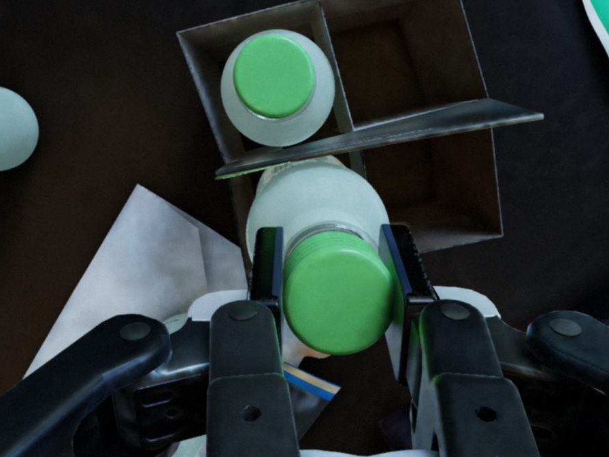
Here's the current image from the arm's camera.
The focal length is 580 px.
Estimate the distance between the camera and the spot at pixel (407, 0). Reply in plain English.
From the viewpoint of this photo, the spot at pixel (407, 0) is 27.9 cm away.
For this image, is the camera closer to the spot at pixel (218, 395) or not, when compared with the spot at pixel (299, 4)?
yes
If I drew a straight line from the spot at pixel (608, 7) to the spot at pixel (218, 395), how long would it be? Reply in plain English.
Between the spot at pixel (608, 7) and the spot at pixel (218, 395), the distance is 34.5 cm.
